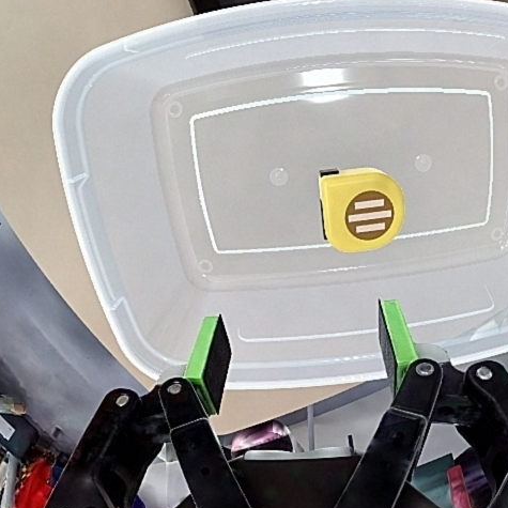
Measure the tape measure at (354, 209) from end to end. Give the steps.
Actual size: about 5.9 cm
Edges: (320, 211), (405, 207)
Size in pixels = sqrt((405 - 320)^2 + (211 - 207)^2) = 85 px
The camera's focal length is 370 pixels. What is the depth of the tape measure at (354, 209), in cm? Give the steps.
Distance = focal length * actual size / size in pixels = 370 * 5.9 / 85 = 25.7 cm
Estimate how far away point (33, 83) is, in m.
0.24
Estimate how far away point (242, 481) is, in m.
0.08
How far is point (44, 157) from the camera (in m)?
0.26
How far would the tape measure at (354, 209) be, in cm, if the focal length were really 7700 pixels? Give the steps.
Distance = focal length * actual size / size in pixels = 7700 * 5.9 / 85 = 534.5 cm
